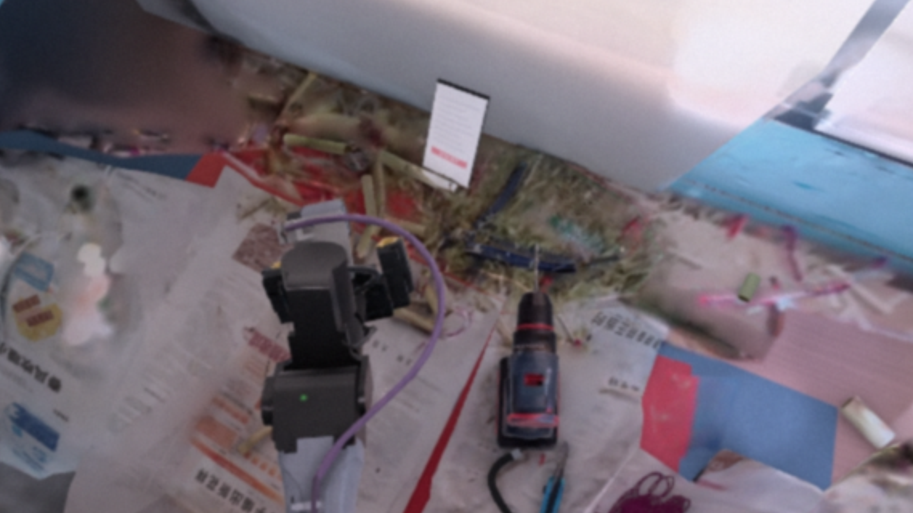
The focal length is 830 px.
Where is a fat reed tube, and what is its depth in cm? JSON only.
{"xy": [878, 432], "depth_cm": 106.5}
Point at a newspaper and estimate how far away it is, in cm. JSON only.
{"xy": [106, 276], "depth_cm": 114.8}
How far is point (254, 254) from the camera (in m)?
1.159
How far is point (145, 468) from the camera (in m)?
1.071
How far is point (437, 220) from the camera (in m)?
1.171
